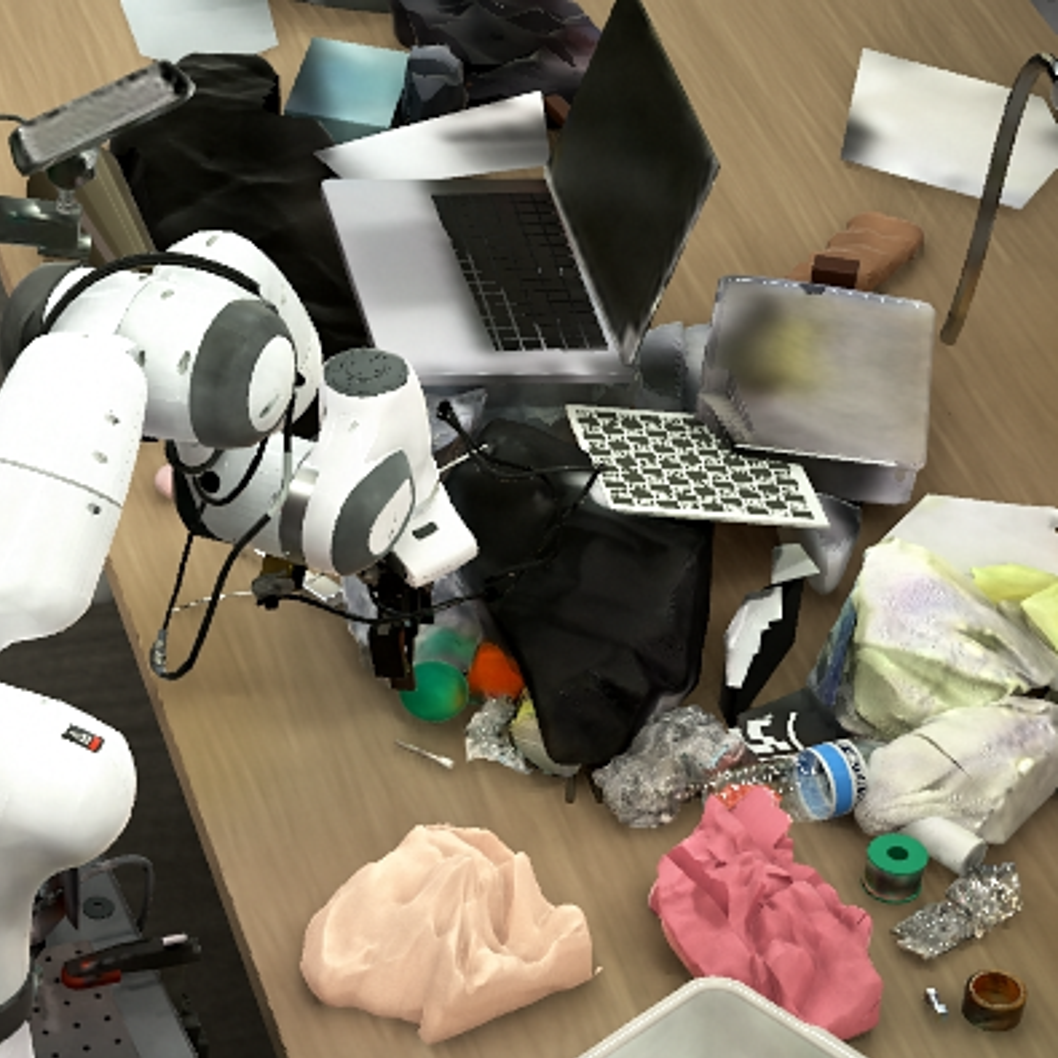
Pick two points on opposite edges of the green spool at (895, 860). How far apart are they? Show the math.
Actual span ≈ 5.7 cm
Edges: (886, 902), (902, 835)
Span in the image = √((902 − 886)² + (902 − 835)²) = 69 px
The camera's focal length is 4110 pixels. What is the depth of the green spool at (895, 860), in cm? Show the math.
Depth = focal length × actual span / span in the image = 4110 × 5.7 / 69 = 339.5 cm
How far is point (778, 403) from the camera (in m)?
3.777
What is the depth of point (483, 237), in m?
3.920
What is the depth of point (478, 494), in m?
3.569
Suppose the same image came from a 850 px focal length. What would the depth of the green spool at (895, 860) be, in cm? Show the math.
Depth = focal length × actual span / span in the image = 850 × 5.7 / 69 = 70.2 cm
